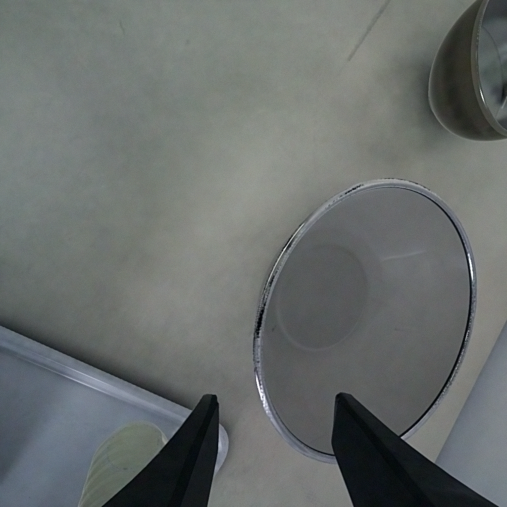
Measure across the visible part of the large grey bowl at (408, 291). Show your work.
True size ≈ 21.3 cm
Opposite edges: (316, 460), (409, 180)
Apparent size = sqrt((409 - 316)^2 + (460 - 180)^2) = 295 px
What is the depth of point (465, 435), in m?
0.352
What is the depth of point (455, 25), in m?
0.223
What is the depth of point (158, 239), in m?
0.193
